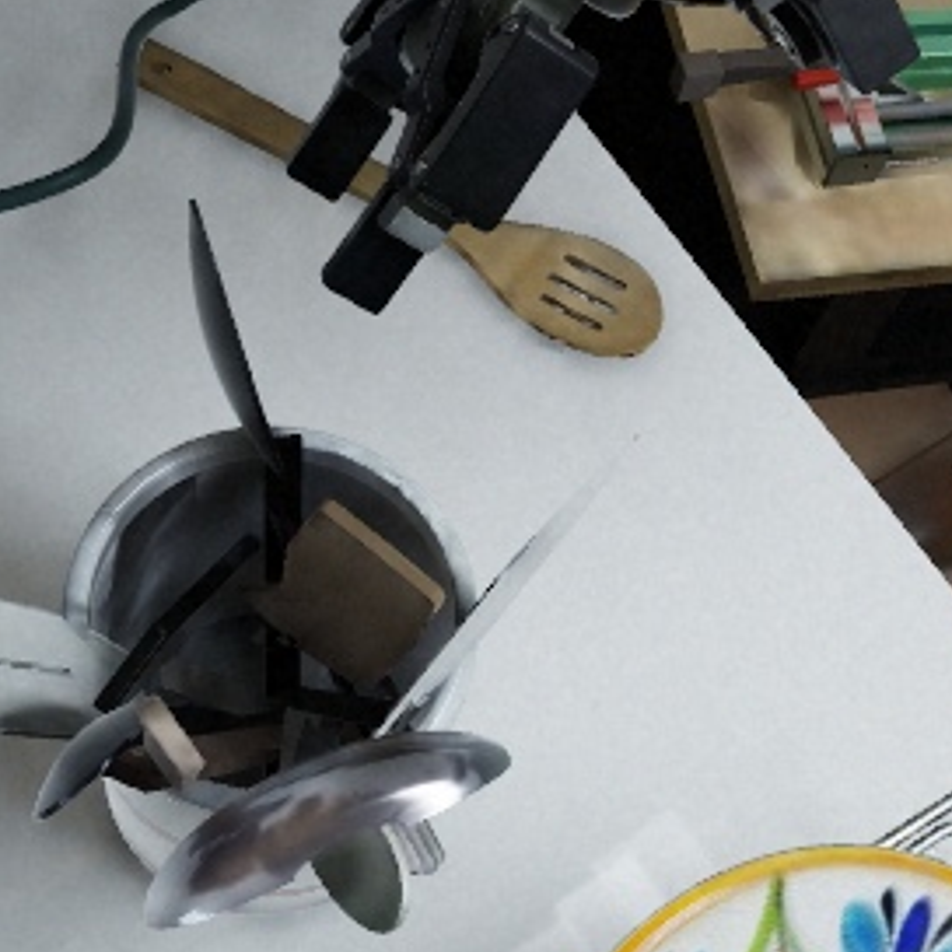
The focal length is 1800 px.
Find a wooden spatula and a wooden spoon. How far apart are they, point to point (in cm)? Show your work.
Wooden spatula: pixel (344, 572), depth ≈ 52.9 cm
Wooden spoon: pixel (519, 264), depth ≈ 88.3 cm
Gap across the image ≈ 13.8 cm
Depth gap = 88.3 - 52.9 = 35.4 cm
Straight-line distance = sqrt(gap across the image^2 + depth gap^2) = sqrt(13.8^2 + 35.4^2) = 38.0 cm
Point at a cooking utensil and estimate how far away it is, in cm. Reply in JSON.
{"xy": [323, 701], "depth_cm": 65.4}
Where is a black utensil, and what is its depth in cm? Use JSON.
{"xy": [229, 565], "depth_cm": 60.6}
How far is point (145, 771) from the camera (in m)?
0.53
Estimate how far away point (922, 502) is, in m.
2.01
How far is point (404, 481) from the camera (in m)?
0.64
